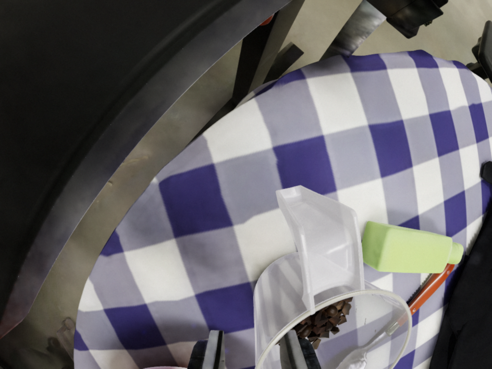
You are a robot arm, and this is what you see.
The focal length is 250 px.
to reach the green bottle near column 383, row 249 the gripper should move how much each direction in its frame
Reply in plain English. In the end effector's own frame, reaching the green bottle takes a move of 9.1 centimeters to the right, 3.6 centimeters up and 4.0 centimeters forward.
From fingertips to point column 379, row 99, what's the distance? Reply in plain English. Point column 379, row 99 is located 19.7 centimeters from the end effector's fingertips.
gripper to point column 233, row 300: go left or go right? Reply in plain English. To line up with point column 233, row 300, the gripper must shift left.
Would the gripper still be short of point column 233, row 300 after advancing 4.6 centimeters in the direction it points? yep
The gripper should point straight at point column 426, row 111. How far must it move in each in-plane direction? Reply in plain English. Lining up the fingers on point column 426, row 111 means moving them 16.5 centimeters to the right and 14.6 centimeters up.
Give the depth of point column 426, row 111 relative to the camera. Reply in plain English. The z-distance from the camera to point column 426, row 111 is 18.0 centimeters.
